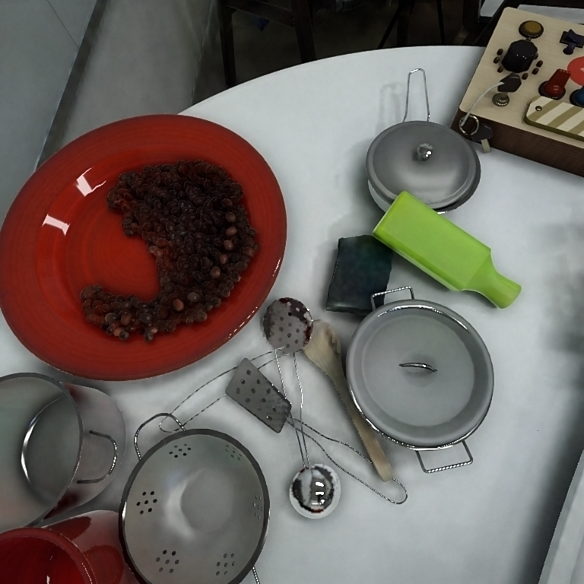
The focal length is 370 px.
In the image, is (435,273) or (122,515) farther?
(435,273)

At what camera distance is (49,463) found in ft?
0.929

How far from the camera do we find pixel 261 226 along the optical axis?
0.321 meters

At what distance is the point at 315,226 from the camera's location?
33.8cm

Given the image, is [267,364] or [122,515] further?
[267,364]

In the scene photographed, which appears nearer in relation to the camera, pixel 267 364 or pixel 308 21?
pixel 267 364

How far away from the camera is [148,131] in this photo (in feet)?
1.190

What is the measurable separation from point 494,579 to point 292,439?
0.159m

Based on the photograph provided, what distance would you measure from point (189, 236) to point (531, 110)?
1.060 feet

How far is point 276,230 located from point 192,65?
4.019ft

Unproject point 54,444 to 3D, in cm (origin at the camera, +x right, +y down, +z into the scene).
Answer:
(-18.7, 12.0, 28.8)

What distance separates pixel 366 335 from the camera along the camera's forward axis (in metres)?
0.264

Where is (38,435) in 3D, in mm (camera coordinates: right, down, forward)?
(-201, 114, 291)

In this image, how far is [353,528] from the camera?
0.257m

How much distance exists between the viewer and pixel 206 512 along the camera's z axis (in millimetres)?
259

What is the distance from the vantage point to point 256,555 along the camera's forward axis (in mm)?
220

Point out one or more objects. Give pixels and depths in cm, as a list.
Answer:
- green bottle (433, 234): 28.4 cm
- steel perforated bowl (217, 524): 25.7 cm
- dark green sponge (349, 287): 29.8 cm
- small steel ladle (306, 490): 24.5 cm

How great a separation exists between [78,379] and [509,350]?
35.1cm
